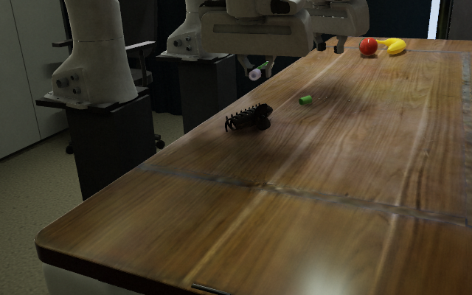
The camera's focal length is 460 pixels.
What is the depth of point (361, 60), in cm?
135.8
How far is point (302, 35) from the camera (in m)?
0.747
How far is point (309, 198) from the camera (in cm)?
61.3
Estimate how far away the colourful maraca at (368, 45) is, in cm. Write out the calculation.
Real span ≈ 5.7 cm
Opposite edges: (362, 39), (375, 52)
Apparent span = √((375 − 362)² + (52 − 39)²) = 18 px
Depth = focal length × real span ÷ apparent span = 460 × 5.7 ÷ 18 = 145.7 cm
